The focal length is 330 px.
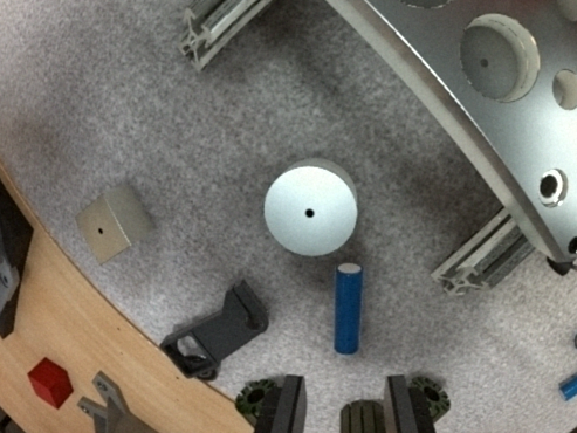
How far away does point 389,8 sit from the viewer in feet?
0.347

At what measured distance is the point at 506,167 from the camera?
116 millimetres

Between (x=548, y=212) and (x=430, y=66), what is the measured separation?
87mm

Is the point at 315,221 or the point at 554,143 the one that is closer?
the point at 554,143

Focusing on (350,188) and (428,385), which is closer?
(350,188)

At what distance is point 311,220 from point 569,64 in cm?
15.0

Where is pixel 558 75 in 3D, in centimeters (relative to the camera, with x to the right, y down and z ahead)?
(12.7, -6.6, 10.9)

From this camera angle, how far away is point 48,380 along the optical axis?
29.1 centimetres

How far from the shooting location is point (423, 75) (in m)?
0.114

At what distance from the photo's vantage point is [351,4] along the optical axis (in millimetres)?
112

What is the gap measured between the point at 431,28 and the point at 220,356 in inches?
9.45

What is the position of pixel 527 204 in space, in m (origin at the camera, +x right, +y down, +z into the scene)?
(0.106, -0.003, 0.120)

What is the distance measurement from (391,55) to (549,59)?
73 millimetres

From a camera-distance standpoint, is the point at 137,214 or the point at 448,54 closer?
the point at 448,54

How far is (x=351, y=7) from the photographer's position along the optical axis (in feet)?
0.377

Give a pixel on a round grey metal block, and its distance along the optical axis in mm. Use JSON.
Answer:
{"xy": [304, 197], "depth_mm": 168}

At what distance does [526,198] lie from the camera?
0.119 metres

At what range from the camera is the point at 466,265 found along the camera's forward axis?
17.3 centimetres

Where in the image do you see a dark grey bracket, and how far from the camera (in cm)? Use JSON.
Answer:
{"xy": [244, 302], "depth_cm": 21.7}

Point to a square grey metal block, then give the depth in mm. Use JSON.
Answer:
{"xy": [100, 229], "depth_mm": 199}
